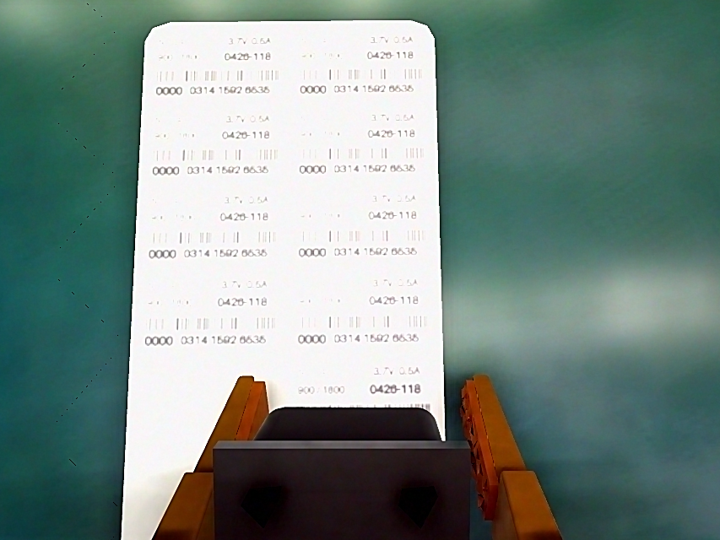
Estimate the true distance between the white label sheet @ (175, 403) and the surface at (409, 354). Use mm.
73 mm

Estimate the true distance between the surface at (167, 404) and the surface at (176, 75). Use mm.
105 mm

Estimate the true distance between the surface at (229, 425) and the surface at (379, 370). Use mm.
50 mm

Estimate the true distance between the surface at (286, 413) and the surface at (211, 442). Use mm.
62 mm

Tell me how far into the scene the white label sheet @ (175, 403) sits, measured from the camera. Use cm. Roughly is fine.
16 cm

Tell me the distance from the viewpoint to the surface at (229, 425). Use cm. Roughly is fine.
13 cm

